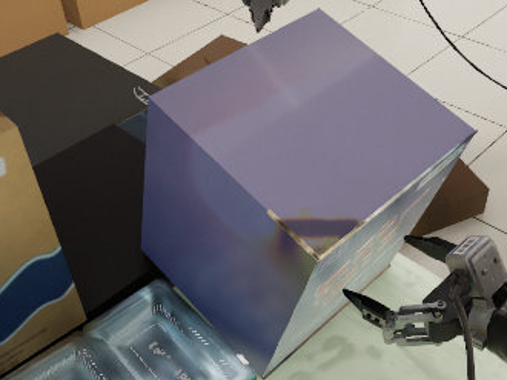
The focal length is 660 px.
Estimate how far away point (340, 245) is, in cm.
56.0
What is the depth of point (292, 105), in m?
0.64
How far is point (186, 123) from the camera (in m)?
0.60
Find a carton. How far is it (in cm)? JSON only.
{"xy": [281, 191], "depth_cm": 57.2}
